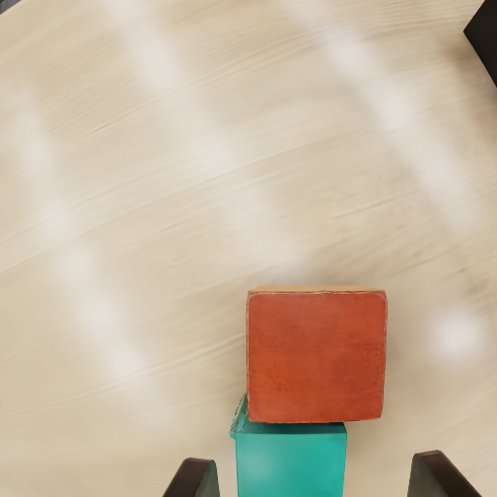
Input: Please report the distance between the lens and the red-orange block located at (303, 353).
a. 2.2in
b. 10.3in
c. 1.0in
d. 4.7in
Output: d
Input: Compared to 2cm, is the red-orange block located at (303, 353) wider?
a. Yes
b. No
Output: a
